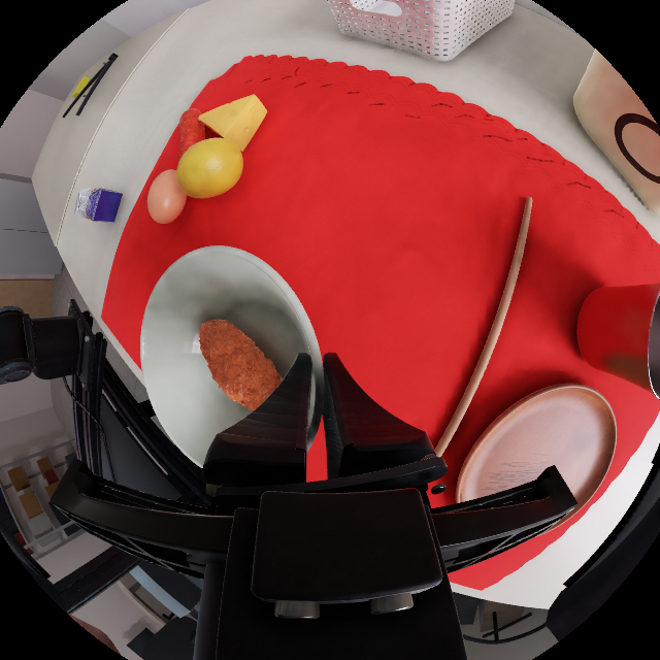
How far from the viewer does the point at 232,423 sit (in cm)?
16.5

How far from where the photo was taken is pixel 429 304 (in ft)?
0.564

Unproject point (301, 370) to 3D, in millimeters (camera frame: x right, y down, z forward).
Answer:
(-11, 16, 101)

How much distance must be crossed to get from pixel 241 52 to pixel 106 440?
2.265 ft

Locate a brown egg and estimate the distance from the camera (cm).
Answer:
[166,196], 19.3 cm

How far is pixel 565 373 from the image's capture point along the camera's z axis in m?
0.143

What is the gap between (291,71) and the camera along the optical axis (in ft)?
0.593

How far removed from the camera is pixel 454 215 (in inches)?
6.29

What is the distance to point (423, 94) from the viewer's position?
15.1 centimetres

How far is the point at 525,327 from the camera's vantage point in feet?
0.499

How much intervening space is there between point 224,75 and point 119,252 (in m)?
0.269

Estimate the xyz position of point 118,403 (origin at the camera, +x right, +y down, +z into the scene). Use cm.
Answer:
(-36.2, 12.6, 34.2)

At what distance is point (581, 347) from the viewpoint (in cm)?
12.9

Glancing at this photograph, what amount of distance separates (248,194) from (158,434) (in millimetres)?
364

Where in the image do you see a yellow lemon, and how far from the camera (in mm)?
[213,160], 163 mm

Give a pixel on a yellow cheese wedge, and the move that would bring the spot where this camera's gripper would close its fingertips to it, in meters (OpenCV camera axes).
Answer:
[242,126], offset (-0.072, -0.201, 0.057)

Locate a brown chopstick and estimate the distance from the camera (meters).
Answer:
[494,330], 0.153 meters

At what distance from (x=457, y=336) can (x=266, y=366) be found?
0.412 feet

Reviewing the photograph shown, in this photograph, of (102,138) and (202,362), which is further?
(102,138)

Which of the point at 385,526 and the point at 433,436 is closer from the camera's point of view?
the point at 385,526

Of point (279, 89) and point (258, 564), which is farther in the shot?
point (279, 89)
